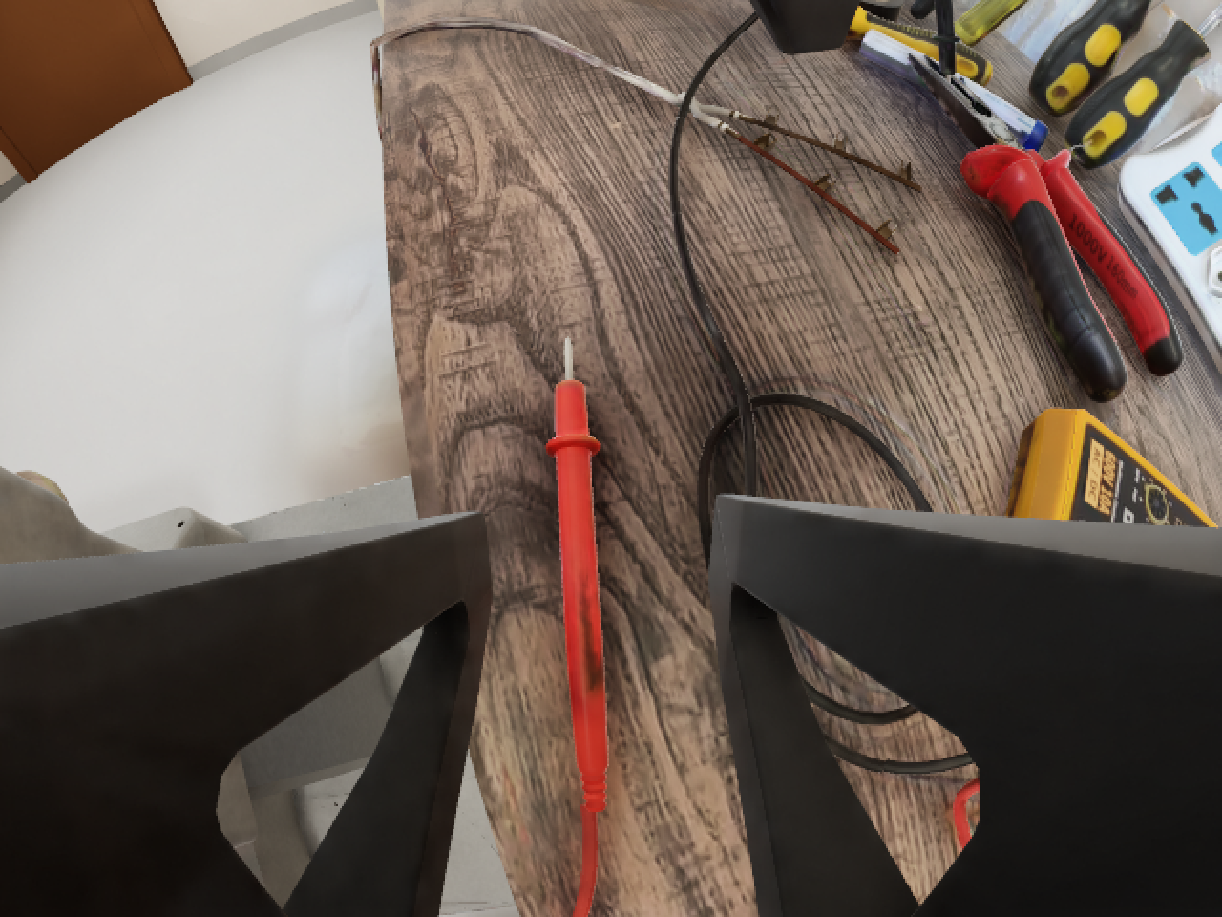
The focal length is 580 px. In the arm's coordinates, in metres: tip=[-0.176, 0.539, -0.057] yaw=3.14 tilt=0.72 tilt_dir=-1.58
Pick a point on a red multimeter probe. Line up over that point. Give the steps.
Red multimeter probe: pixel (592, 684)
Spot straight below the gripper: (601, 592)
Gap right in the picture ≈ -0.002 m
Gap up in the picture ≈ -0.020 m
Picture right, in the arm's axes = (cos(yaw), sin(yaw)) = (cos(3.14), sin(3.14)) = (-1.000, 0.002)
Picture up, in the arm's axes = (-sin(yaw), cos(yaw)) = (-0.002, -1.000)
Move = gap right · picture right + gap up · picture up = -0.002 · (-1.000, 0.002) + (-0.020) · (-0.002, -1.000) = (0.002, 0.020) m
New position = tip + move = (-0.176, 0.539) + (0.002, 0.020) = (-0.174, 0.559) m
Length of the move = √(0.002² + 0.020²) = 0.02010 m
Lined up before moving (within 0.02 m)? 0.02010 ≥ 0.02, so no
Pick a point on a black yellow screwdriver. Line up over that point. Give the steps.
Black yellow screwdriver: pixel (1133, 96)
Spot straight below the gripper: (601, 592)
Gap right in the picture ≈ 0.226 m
Gap up in the picture ≈ 0.178 m
Picture right, in the arm's axes = (cos(yaw), sin(yaw)) = (cos(3.14), sin(3.14)) = (-1.000, 0.002)
Picture up, in the arm's axes = (-sin(yaw), cos(yaw)) = (-0.002, -1.000)
Move = gap right · picture right + gap up · picture up = 0.226 · (-1.000, 0.002) + 0.178 · (-0.002, -1.000) = (-0.226, -0.178) m
New position = tip + move = (-0.176, 0.539) + (-0.226, -0.178) = (-0.402, 0.361) m
Length of the move = √((-0.226)² + (-0.178)²) = 0.288 m
Lined up before moving (within 0.02 m)? 0.288 ≥ 0.02, so no
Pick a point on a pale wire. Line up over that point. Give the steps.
Pale wire: pixel (377, 77)
Spot straight below the gripper: (601, 592)
Gap right in the picture ≈ -0.107 m
Gap up in the picture ≈ 0.226 m
Picture right, in the arm's axes = (cos(yaw), sin(yaw)) = (cos(3.14), sin(3.14)) = (-1.000, 0.002)
Picture up, in the arm's axes = (-sin(yaw), cos(yaw)) = (-0.002, -1.000)
Move = gap right · picture right + gap up · picture up = -0.107 · (-1.000, 0.002) + 0.226 · (-0.002, -1.000) = (0.107, -0.226) m
New position = tip + move = (-0.176, 0.539) + (0.107, -0.226) = (-0.069, 0.313) m
Length of the move = √(0.107² + (-0.226)²) = 0.250 m
Lined up before moving (within 0.02 m)? 0.250 ≥ 0.02, so no
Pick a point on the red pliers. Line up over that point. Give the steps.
Red pliers: pixel (1032, 213)
Spot straight below the gripper: (601, 592)
Gap right in the picture ≈ 0.139 m
Gap up in the picture ≈ 0.109 m
Picture right, in the arm's axes = (cos(yaw), sin(yaw)) = (cos(3.14), sin(3.14)) = (-1.000, 0.002)
Picture up, in the arm's axes = (-sin(yaw), cos(yaw)) = (-0.002, -1.000)
Move = gap right · picture right + gap up · picture up = 0.139 · (-1.000, 0.002) + 0.109 · (-0.002, -1.000) = (-0.139, -0.109) m
New position = tip + move = (-0.176, 0.539) + (-0.139, -0.109) = (-0.315, 0.430) m
Length of the move = √((-0.139)² + (-0.109)²) = 0.177 m
Lined up before moving (within 0.02 m)? 0.177 ≥ 0.02, so no
